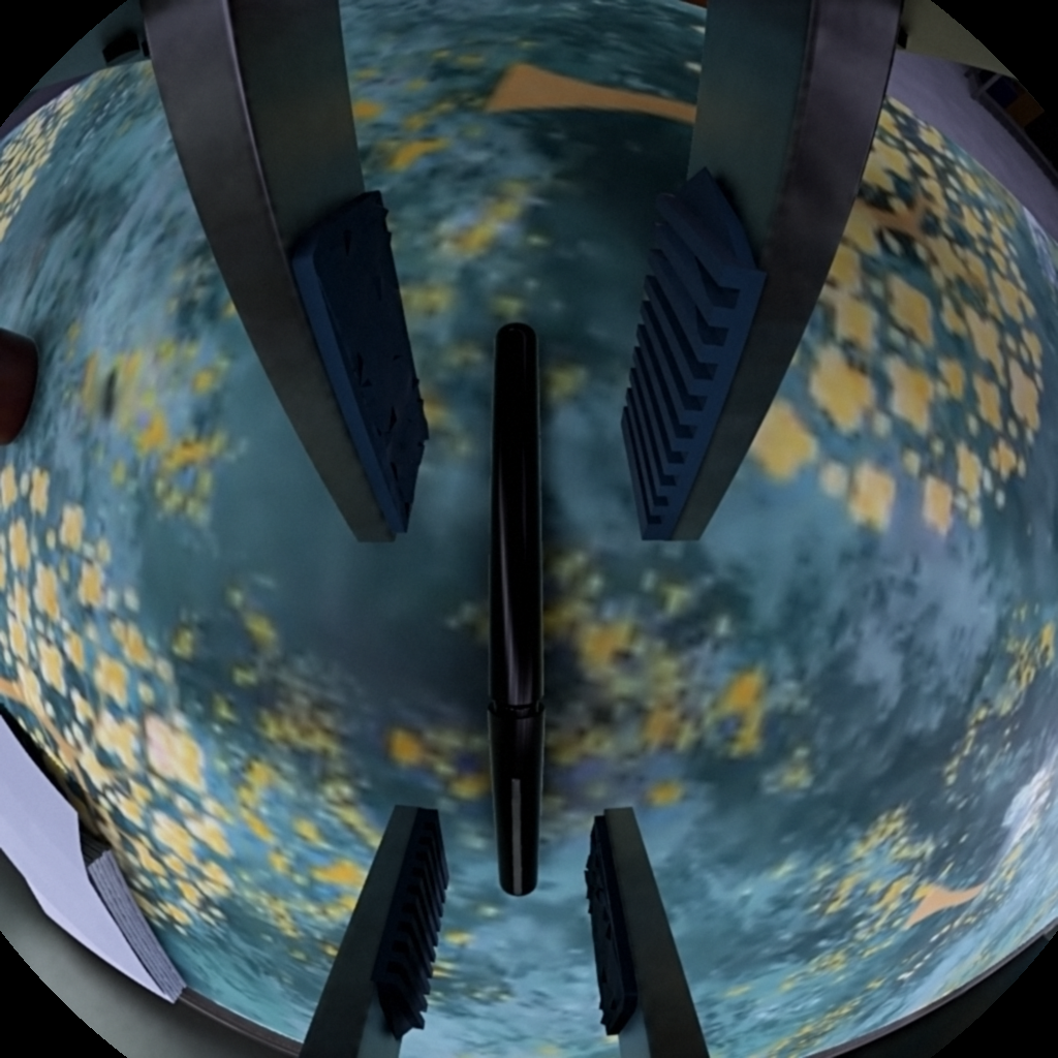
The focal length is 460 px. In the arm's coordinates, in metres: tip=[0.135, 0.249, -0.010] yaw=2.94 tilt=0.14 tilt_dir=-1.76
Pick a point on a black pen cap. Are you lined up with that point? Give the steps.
Black pen cap: pixel (511, 835)
Spot straight below the gripper: (514, 831)
Gap right in the image ≈ -0.002 m
Gap up in the image ≈ -0.002 m
Image right, in the arm's axes = (cos(yaw), sin(yaw)) = (cos(2.94), sin(2.94)) = (-0.980, 0.200)
Image up, in the arm's axes = (-sin(yaw), cos(yaw)) = (-0.200, -0.980)
Move = gap right * image right + gap up * image up = -0.002 * (-0.980, 0.200) + (-0.002) * (-0.200, -0.980) = (0.002, 0.002) m
Goal = tip + move = (0.135, 0.249) + (0.002, 0.002) = (0.137, 0.251) m
Length of the move = sqrt(0.002^2 + 0.002^2) = 0.003 m
Lined up (within 0.02 m)? 0.003 < 0.02, so yes
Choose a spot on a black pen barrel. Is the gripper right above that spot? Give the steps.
Black pen barrel: pixel (508, 462)
Spot straight below the gripper: (514, 831)
Gap right in the image ≈ -0.001 m
Gap up in the image ≈ 0.080 m
Image right, in the arm's axes = (cos(yaw), sin(yaw)) = (cos(2.94), sin(2.94)) = (-0.980, 0.200)
Image up, in the arm's axes = (-sin(yaw), cos(yaw)) = (-0.200, -0.980)
Move = gap right * image right + gap up * image up = -0.001 * (-0.980, 0.200) + 0.080 * (-0.200, -0.980) = (-0.015, -0.079) m
Goal = tip + move = (0.135, 0.249) + (-0.015, -0.079) = (0.120, 0.170) m
Length of the move = sqrt((-0.015)^2 + (-0.079)^2) = 0.080 m
Lined up (within 0.02 m)? 0.080 >= 0.02, so no
